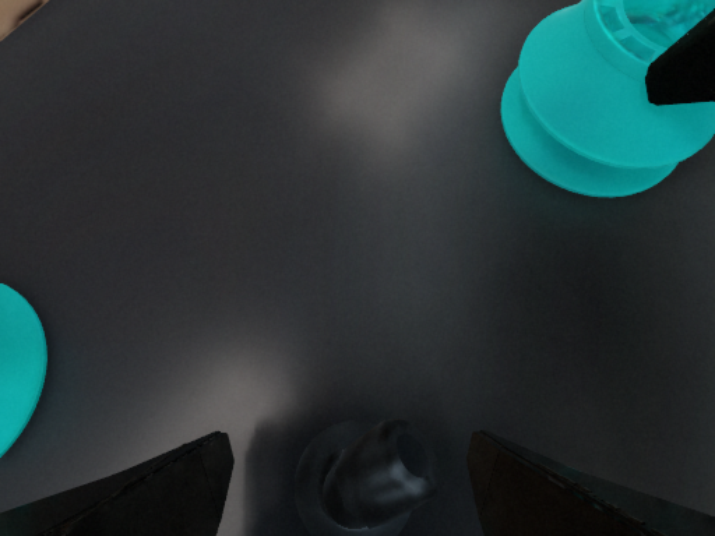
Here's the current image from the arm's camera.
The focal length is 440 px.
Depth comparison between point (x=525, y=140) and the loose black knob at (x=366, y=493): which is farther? Point (x=525, y=140)
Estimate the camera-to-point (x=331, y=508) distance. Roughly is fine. 9 cm
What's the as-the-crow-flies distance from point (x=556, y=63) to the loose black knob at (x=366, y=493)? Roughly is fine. 12 cm
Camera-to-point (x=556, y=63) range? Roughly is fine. 13 cm
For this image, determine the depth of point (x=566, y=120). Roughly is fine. 13 cm
